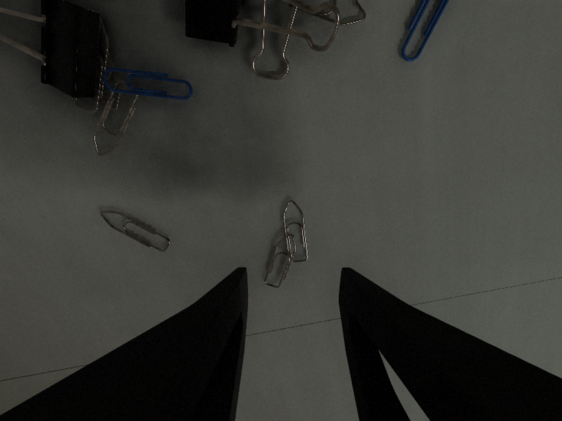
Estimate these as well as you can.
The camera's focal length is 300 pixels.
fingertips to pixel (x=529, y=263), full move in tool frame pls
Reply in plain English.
It's 10.9cm right, 1.4cm down and 3.2cm forward in the gripper's frame.
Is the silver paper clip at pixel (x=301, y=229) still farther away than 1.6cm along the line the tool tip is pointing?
yes
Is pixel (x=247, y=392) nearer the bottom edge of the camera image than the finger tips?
Yes.
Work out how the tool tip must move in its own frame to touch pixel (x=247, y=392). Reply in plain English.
It's 2.4cm left, 10.5cm down and 3.2cm forward.
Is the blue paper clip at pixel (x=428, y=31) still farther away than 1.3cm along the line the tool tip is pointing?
yes
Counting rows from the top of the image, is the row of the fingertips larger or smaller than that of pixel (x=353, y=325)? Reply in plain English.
The row number is smaller for the fingertips.
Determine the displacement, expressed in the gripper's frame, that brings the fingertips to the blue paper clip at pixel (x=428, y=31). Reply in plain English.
It's 4.3cm right, 7.7cm up and 2.9cm forward.
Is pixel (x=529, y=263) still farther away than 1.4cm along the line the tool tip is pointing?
yes
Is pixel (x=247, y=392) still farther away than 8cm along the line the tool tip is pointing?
no
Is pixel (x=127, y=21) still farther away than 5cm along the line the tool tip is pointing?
no
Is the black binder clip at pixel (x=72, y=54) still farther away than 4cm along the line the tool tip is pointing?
no
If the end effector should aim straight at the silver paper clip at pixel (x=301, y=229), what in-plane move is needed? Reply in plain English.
0.5cm right and 0.5cm up.
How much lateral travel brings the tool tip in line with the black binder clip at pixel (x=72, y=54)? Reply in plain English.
Roughly 6.6cm left.
